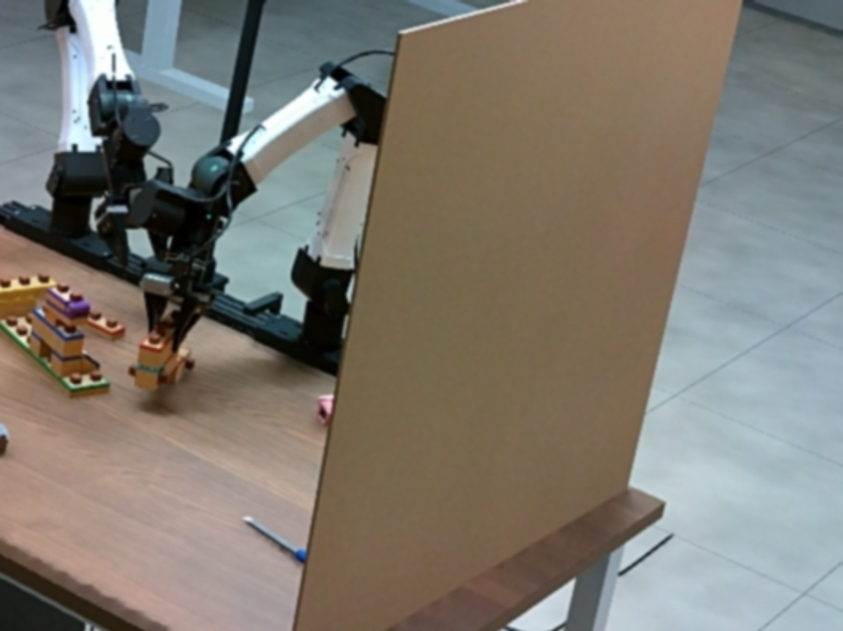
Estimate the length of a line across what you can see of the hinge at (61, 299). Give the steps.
Physical span: about 7.3 cm
Endpoints: (47, 289), (88, 320)
Apparent span = sqrt((88 - 47)^2 + (320 - 289)^2) = 51 px
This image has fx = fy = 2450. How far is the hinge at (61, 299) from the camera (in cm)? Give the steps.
Distance = focal length * physical span / apparent span = 2450 * 7.3 / 51 = 350.7 cm
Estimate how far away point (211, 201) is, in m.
3.440
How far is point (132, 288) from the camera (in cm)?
378.1
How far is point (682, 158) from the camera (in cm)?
316.8
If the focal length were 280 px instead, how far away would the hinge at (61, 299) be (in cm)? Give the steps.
Distance = focal length * physical span / apparent span = 280 * 7.3 / 51 = 40.1 cm
